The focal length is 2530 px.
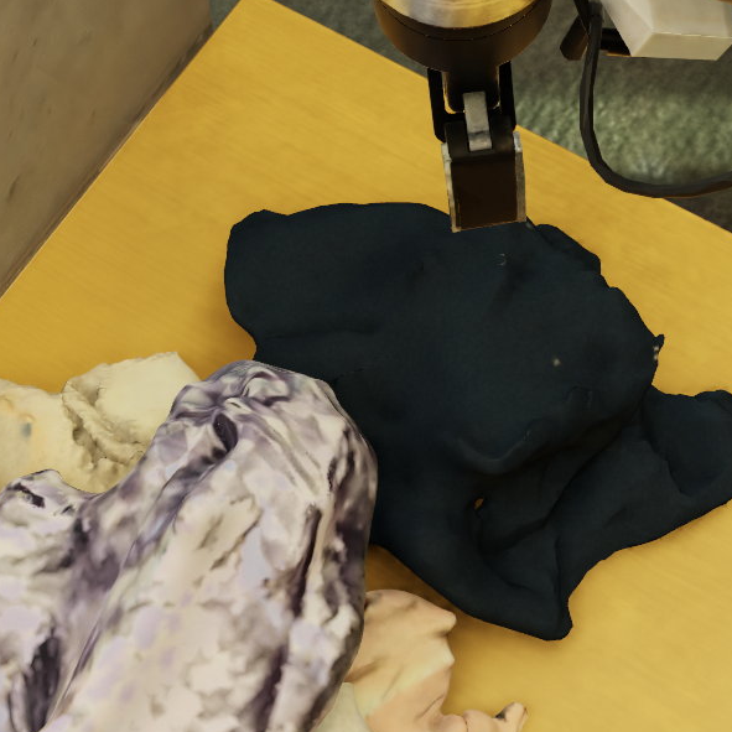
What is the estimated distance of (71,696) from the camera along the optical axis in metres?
1.20

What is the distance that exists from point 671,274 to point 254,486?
0.34 metres

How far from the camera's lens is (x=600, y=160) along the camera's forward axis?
3.077 ft

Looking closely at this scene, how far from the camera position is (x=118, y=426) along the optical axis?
4.321ft

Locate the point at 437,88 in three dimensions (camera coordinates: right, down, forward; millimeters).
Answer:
(30, -117, 1064)

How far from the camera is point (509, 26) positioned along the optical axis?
1.00 m

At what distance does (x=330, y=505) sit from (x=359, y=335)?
12.6 centimetres

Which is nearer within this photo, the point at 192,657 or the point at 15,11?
the point at 192,657

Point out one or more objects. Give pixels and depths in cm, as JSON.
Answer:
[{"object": "dark blue shirt", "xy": [509, 359], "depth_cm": 125.8}]

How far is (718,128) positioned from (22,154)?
1.07m

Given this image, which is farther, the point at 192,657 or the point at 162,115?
the point at 162,115

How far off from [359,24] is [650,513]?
45.39 inches

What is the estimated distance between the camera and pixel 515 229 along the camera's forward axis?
1.31 m

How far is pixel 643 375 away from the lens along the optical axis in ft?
4.21

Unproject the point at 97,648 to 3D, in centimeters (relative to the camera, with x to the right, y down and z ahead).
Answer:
(-12.7, 13.3, 119.3)

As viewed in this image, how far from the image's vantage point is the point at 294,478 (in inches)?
46.72

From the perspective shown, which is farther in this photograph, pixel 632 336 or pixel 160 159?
pixel 160 159

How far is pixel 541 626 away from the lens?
4.228ft
